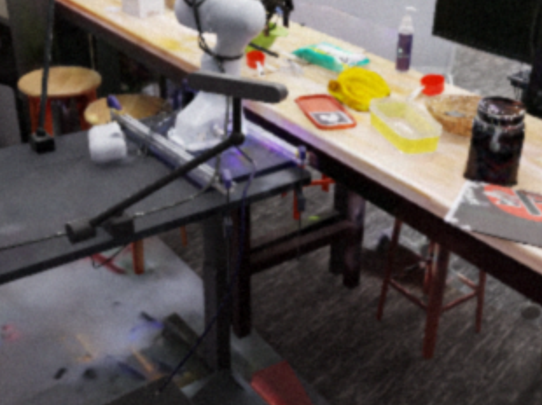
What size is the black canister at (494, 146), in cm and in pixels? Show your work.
Physical span: about 19.4 cm
Edges: (489, 182), (503, 98)
Span in the image = sqrt((503 - 489)^2 + (182 - 98)^2) = 85 px
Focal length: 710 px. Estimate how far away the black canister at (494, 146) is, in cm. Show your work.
Distance from the camera = focal length * physical span / span in the image = 710 * 19.4 / 85 = 162.0 cm
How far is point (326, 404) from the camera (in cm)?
231.7
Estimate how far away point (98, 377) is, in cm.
238.1
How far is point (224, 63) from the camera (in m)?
1.849
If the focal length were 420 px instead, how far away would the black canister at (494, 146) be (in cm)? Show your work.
Distance from the camera = focal length * physical span / span in the image = 420 * 19.4 / 85 = 95.9 cm
